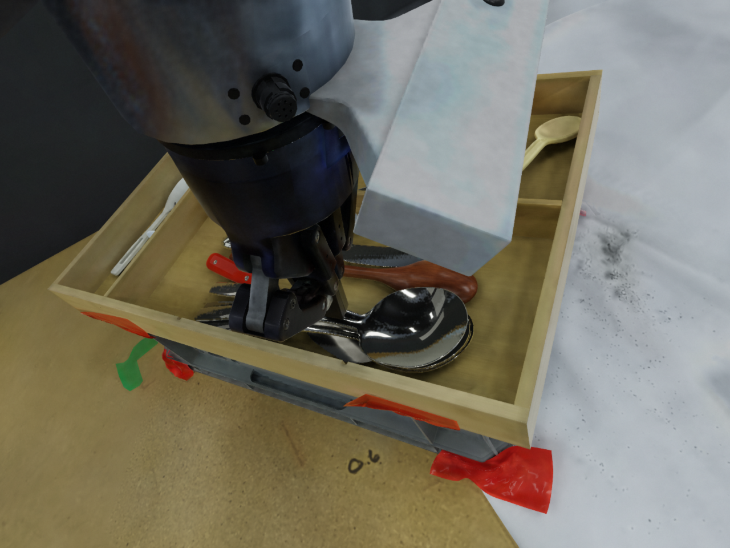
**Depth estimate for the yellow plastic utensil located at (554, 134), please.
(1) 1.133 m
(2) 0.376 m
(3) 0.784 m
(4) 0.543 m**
(2)

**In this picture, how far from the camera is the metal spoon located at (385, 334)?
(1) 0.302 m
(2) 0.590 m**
(1)

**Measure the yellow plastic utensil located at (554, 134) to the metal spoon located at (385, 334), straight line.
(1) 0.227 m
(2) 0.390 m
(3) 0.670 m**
(1)

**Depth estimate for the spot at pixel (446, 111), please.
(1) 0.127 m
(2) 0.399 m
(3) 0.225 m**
(1)

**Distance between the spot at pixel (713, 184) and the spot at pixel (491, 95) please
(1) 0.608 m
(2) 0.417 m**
(2)

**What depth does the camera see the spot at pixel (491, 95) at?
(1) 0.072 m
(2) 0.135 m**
(2)

